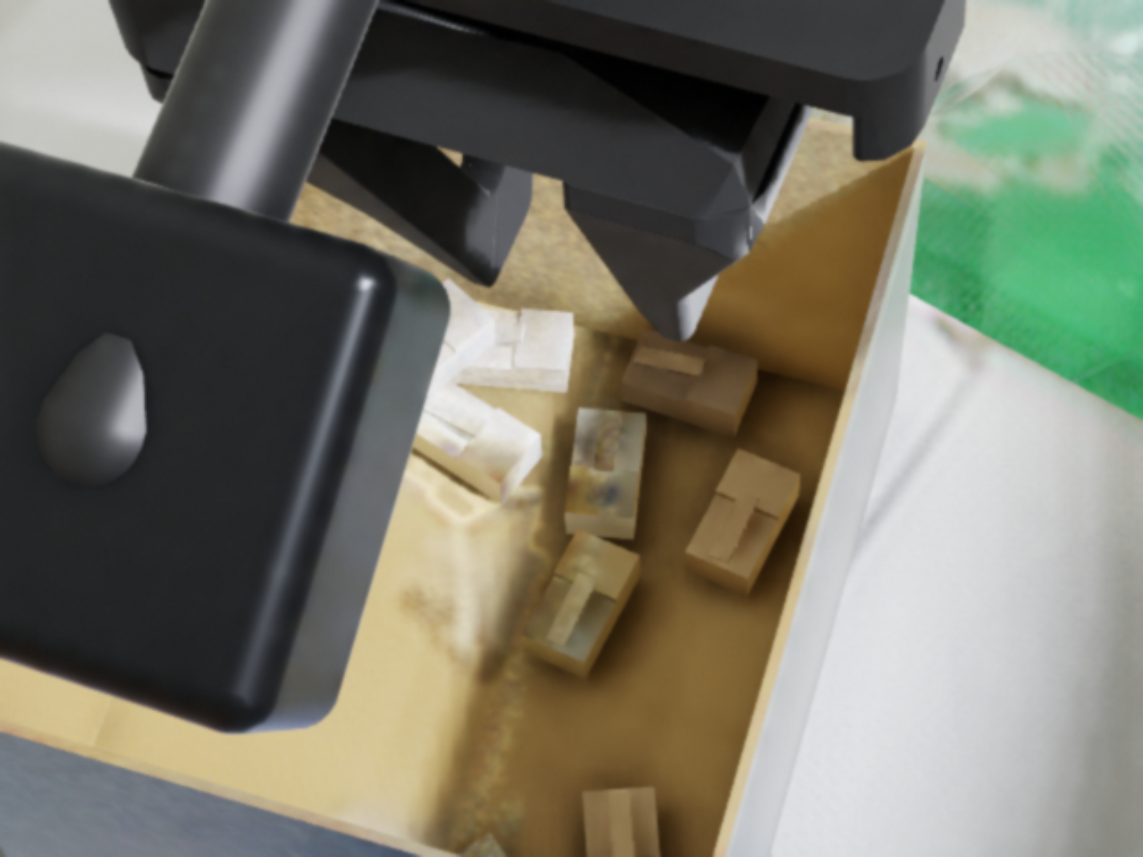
What depth would a depth sensor at the camera report for the small tan block at [575, 582] (centimetres)? Reply in plain English.
Answer:
Somewhere near 48.8 cm.
How long is the small tan block at [575, 582] please (centimetres)? Reply in plain English.
Answer:
I'd put the small tan block at [575, 582] at 2.2 cm.
The small tan block at [575, 582] width (centimetres)? Reply in plain English.
Answer:
Around 1.3 cm, I'd say.
